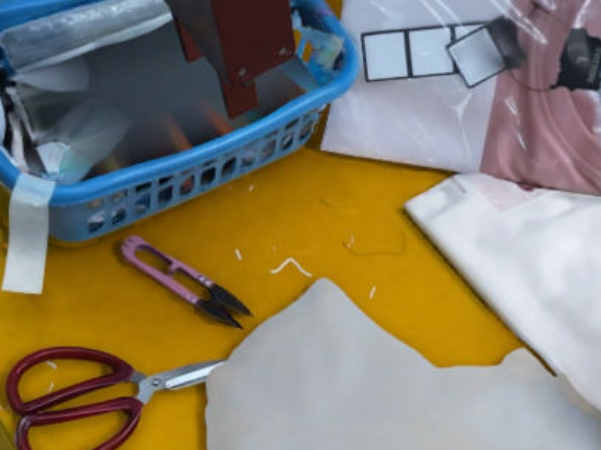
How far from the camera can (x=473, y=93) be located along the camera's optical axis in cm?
84.2

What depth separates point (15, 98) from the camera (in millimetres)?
797

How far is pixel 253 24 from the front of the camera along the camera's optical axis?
55.0 cm

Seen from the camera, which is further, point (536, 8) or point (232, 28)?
point (536, 8)

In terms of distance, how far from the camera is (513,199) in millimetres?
844

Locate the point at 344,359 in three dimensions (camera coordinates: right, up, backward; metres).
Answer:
(0.032, -0.096, -0.740)

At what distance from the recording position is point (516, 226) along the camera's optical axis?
0.825m

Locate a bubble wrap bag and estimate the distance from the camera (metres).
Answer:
(25, 47), 0.774 metres

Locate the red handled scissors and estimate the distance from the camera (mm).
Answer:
(183, 376), 724 mm

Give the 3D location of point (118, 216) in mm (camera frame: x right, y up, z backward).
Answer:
(-138, 7, -793)

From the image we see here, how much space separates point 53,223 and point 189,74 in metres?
0.168

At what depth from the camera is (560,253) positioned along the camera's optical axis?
81.1 centimetres

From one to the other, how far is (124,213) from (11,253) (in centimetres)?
9.6

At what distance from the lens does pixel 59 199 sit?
0.698 m

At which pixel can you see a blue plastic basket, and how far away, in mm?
(334,67), 824 mm

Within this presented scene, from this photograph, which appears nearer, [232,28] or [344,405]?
[232,28]

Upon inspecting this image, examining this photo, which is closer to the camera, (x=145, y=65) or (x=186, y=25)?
(x=186, y=25)

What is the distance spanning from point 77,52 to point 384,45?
0.801 ft

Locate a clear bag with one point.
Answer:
[551,15]

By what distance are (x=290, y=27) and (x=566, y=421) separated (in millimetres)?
354

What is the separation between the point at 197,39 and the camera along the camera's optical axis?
59.4cm
